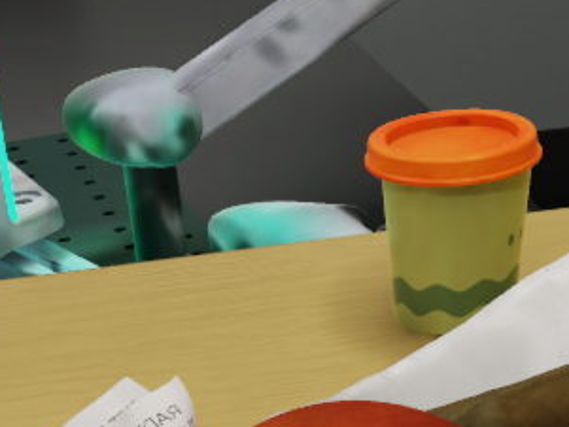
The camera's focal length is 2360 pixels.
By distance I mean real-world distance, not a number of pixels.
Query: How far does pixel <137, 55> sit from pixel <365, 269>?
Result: ~27.4 in
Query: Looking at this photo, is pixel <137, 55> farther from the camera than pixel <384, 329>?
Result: yes
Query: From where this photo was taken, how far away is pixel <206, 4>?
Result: ~59.8 in
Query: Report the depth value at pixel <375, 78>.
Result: ~51.8 in
